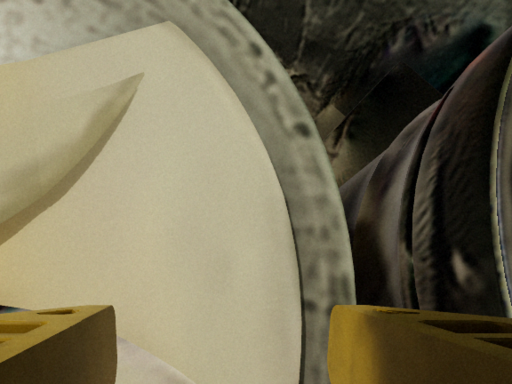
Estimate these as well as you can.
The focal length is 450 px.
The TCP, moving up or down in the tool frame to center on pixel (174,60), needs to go 2 in up.
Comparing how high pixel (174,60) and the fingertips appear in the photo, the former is higher.
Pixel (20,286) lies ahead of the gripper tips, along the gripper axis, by 3 in.
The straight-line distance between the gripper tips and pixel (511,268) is 5 in.
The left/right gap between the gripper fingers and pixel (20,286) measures 3 in to the left.
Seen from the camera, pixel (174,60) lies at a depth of 8 in.
